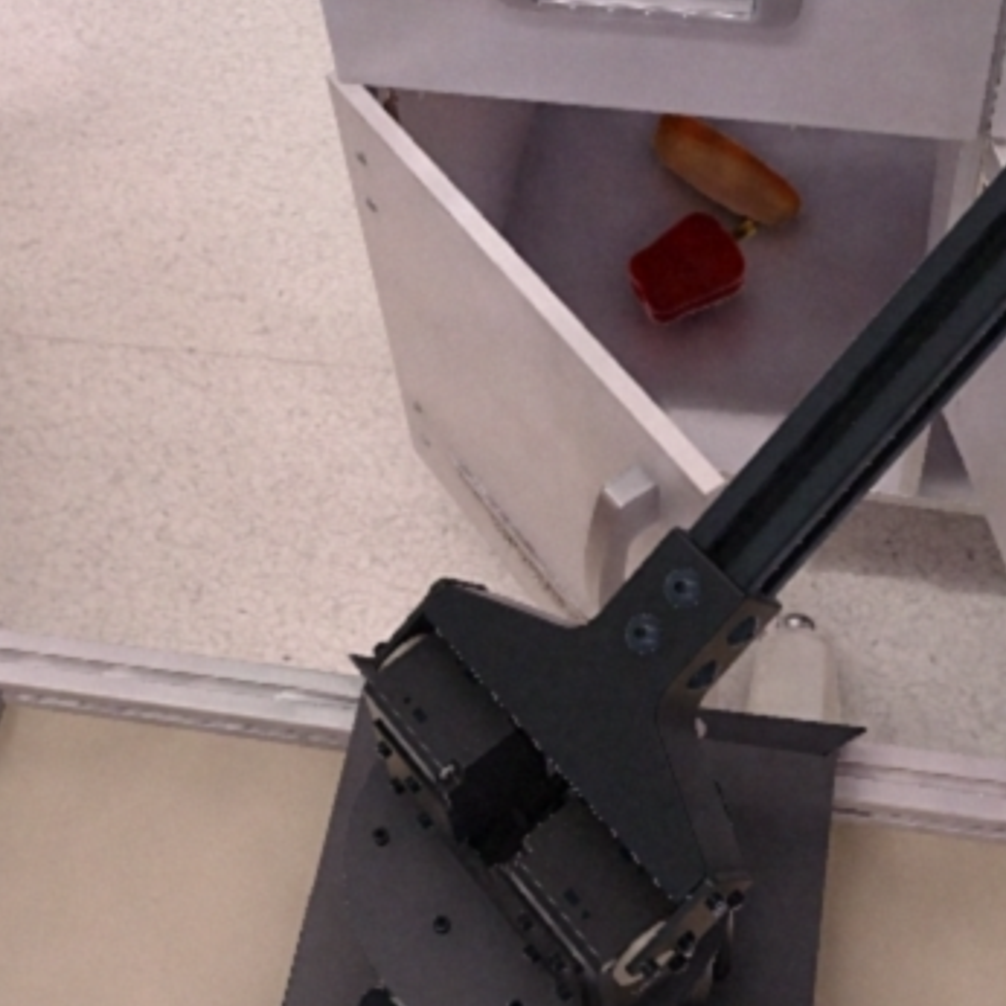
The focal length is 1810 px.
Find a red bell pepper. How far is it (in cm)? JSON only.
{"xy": [702, 251], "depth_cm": 94.6}
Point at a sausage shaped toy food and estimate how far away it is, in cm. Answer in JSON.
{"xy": [725, 178], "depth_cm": 100.3}
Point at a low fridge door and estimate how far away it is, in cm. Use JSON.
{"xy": [527, 391], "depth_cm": 72.5}
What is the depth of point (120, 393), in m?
1.153
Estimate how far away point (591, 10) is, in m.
0.662
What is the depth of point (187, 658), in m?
0.609
